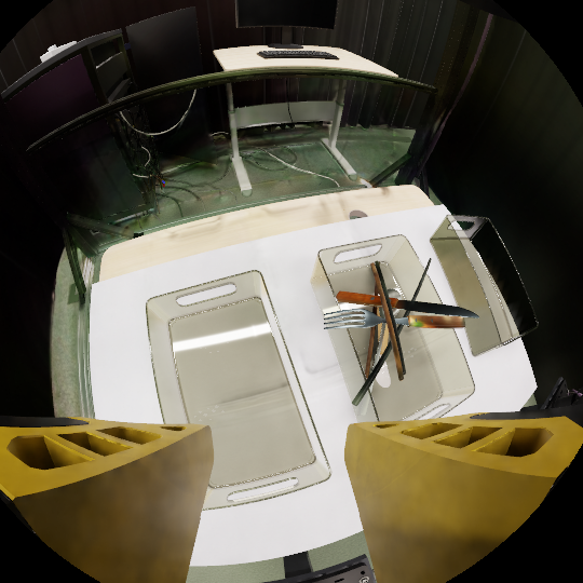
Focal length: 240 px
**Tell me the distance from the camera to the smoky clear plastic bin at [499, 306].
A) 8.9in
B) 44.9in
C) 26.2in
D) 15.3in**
D)

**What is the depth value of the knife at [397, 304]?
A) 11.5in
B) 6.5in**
A)

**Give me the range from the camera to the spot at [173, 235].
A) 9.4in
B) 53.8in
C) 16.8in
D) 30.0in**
C)

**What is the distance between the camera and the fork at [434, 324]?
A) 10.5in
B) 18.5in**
A)

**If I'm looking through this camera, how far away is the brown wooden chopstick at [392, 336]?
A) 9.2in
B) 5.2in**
A)

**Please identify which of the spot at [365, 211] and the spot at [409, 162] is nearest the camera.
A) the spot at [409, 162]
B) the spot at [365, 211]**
B)

